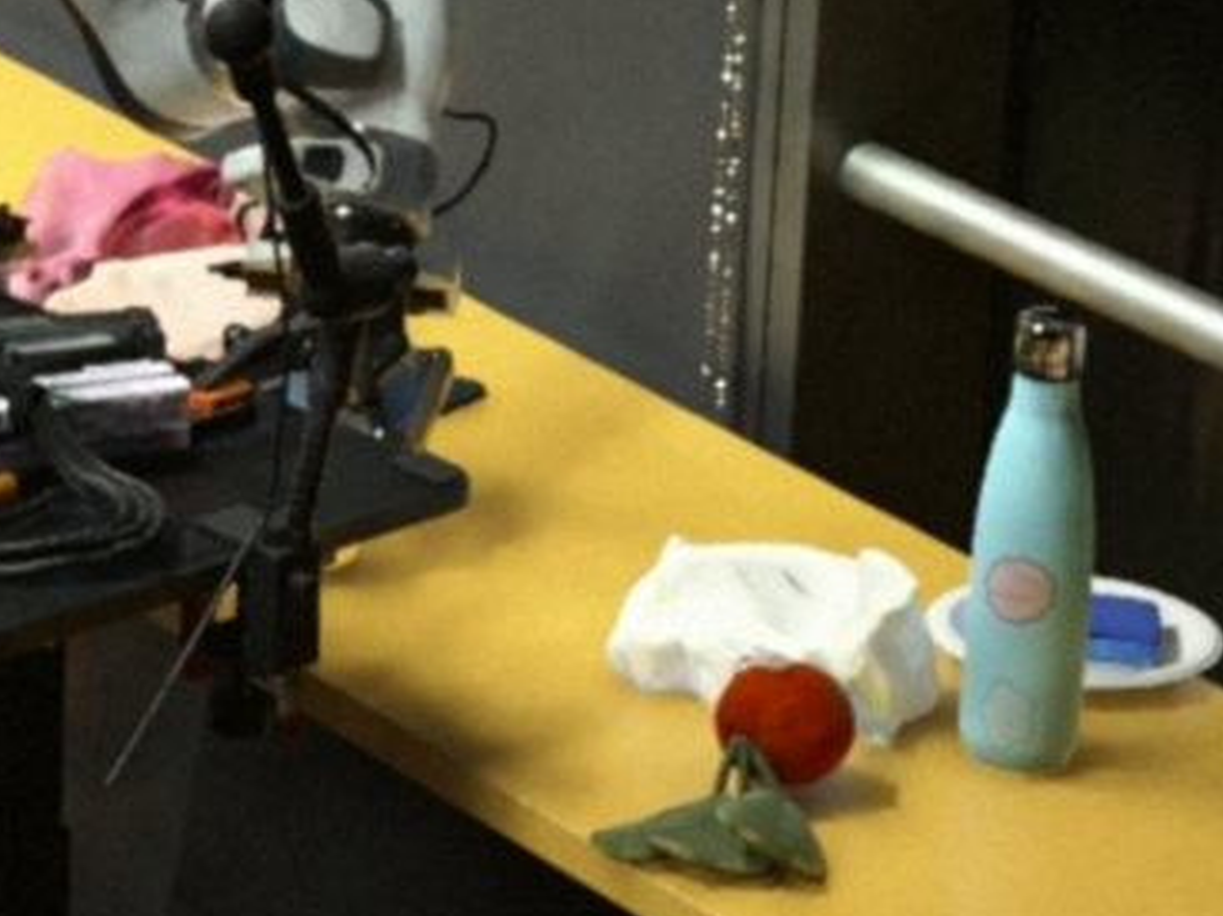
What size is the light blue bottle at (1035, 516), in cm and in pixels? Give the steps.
Physical span ~ 23.1 cm
Endpoints: (1016, 772), (1046, 379)
Span in pixels = sqrt((1046 - 1016)**2 + (772 - 379)**2) = 394 px
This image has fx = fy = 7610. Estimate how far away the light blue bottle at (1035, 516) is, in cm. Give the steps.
Depth = focal length * physical span / span in pixels = 7610 * 23.1 / 394 = 446.2 cm
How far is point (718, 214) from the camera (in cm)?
482.5
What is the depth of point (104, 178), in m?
4.932
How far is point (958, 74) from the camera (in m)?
4.833
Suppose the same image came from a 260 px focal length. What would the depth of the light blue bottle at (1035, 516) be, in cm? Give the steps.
Depth = focal length * physical span / span in pixels = 260 * 23.1 / 394 = 15.2 cm
